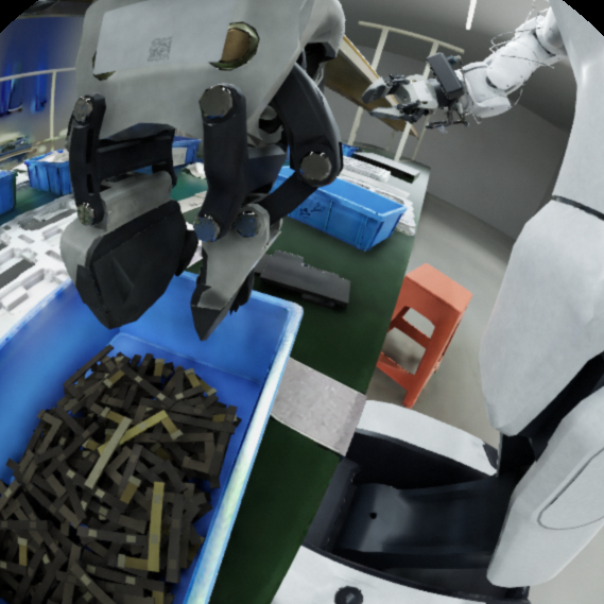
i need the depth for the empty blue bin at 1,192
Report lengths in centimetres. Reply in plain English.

I'd estimate 29.4 cm.

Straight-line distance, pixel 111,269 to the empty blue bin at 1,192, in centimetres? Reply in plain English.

They're about 51.5 cm apart.

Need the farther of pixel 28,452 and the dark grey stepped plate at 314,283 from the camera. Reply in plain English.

The dark grey stepped plate at 314,283 is deeper.

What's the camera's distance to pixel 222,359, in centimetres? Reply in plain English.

Around 17.8 cm.

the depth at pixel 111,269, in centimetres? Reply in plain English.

Its depth is about 8.6 cm.

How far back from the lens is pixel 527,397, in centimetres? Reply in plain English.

16.7 cm or so.

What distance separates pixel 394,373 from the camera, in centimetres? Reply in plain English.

Depth: 113.4 cm.

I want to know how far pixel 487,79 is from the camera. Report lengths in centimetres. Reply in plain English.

Estimated at 35.7 cm.

